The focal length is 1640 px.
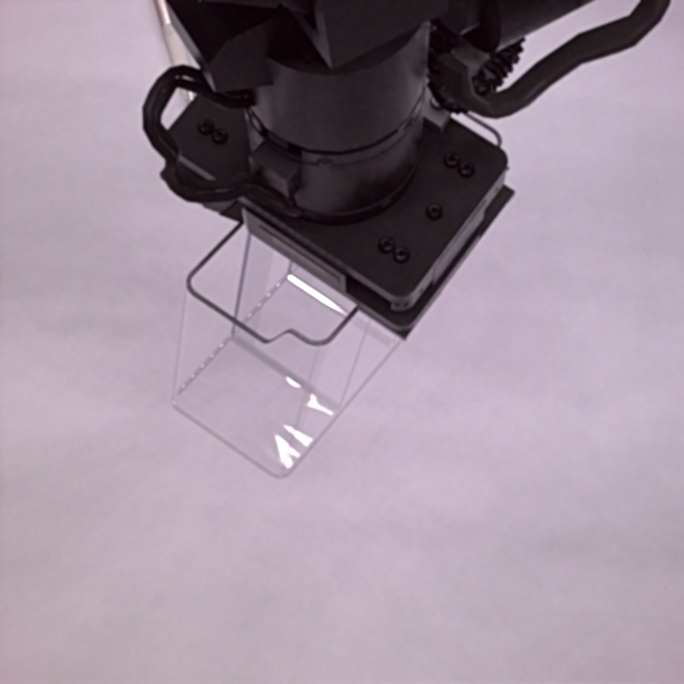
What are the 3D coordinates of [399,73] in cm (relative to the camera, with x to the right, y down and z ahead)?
(1.6, -7.5, 46.1)

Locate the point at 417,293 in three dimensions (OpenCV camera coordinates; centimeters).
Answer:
(2.5, -1.6, 54.4)

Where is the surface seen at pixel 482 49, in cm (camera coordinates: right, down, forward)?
(4.2, -8.8, 49.4)

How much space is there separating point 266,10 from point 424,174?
0.12m

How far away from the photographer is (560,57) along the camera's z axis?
505 mm

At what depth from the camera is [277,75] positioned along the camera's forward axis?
455mm

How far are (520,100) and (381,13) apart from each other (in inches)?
3.85

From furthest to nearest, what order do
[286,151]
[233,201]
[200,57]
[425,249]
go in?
[233,201] → [425,249] → [286,151] → [200,57]

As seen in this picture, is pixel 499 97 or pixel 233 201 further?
pixel 233 201

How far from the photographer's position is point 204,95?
475 millimetres

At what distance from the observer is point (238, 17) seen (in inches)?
17.29

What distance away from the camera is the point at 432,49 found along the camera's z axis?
521 mm

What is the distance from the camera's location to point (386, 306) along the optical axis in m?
0.56

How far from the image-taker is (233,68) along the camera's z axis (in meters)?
0.45

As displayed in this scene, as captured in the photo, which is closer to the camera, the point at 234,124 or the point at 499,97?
the point at 499,97

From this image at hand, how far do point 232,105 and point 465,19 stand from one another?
7.3 centimetres

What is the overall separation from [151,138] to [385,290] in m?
0.11

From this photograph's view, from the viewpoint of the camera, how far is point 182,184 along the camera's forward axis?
488 mm

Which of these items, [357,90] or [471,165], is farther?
[471,165]

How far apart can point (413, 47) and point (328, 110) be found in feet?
0.10

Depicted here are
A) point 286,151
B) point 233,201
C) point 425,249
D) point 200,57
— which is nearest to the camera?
point 200,57

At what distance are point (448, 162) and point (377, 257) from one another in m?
0.04

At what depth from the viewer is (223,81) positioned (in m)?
0.45
